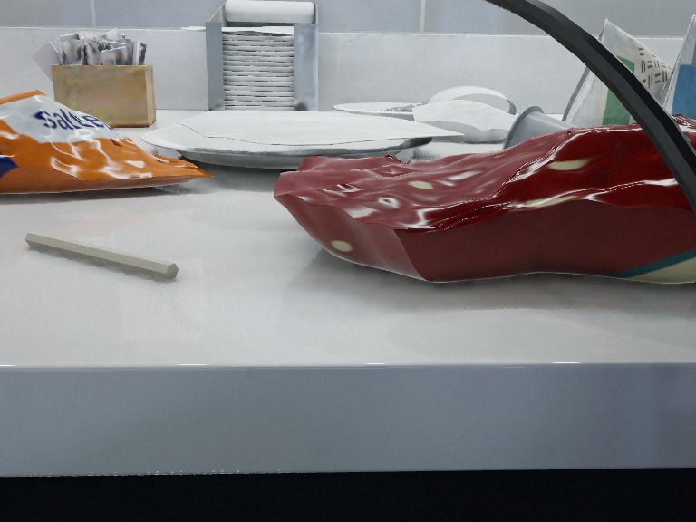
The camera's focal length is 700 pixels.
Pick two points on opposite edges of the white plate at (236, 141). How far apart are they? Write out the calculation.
True size ≈ 20.5 cm
Edges: (142, 139), (432, 139)
Size in the image = 432 − 142 = 290 px
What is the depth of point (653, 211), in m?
0.23
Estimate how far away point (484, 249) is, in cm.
23.5
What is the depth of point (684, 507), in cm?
22.1
